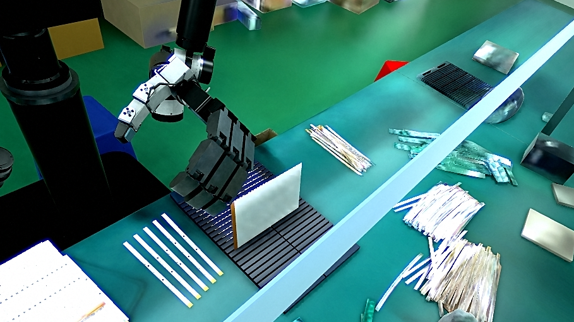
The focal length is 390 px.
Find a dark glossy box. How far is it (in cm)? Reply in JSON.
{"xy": [550, 151], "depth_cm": 140.4}
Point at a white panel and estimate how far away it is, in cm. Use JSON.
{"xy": [26, 285], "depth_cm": 82.3}
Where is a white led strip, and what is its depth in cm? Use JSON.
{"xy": [190, 242], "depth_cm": 98.3}
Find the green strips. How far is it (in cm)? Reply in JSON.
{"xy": [479, 159], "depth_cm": 142.8}
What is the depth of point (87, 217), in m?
1.22
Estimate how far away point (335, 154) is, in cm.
131.8
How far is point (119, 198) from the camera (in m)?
1.44
